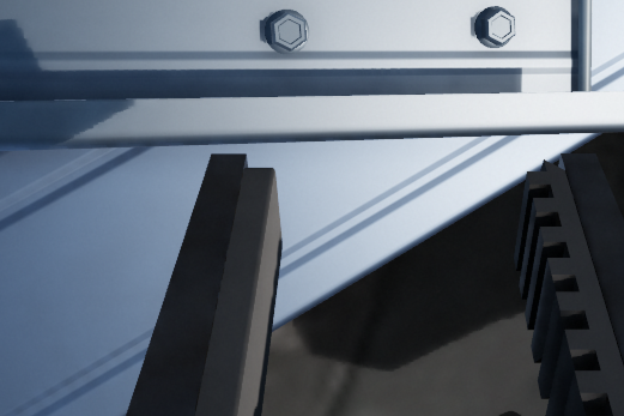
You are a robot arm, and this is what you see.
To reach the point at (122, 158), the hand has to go left.
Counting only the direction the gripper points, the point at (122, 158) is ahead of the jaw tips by 8 cm.
